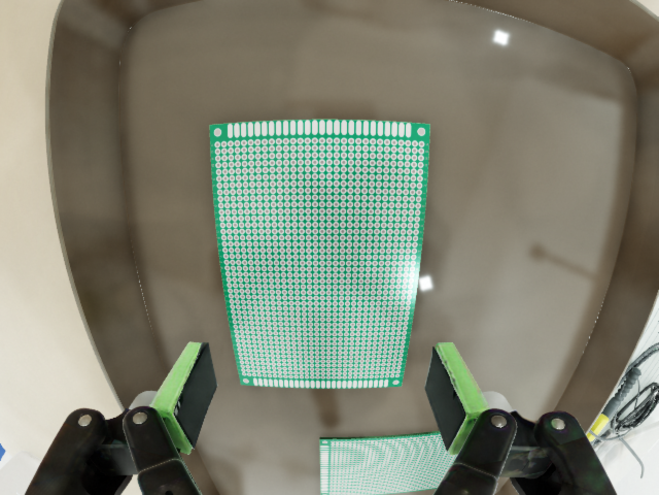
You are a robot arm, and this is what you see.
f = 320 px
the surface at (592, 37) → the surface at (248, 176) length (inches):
6.5
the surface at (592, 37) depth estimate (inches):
3.4
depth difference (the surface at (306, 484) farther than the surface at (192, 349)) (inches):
3.0
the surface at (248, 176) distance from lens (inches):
4.4
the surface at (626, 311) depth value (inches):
4.7
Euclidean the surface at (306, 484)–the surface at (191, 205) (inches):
7.8
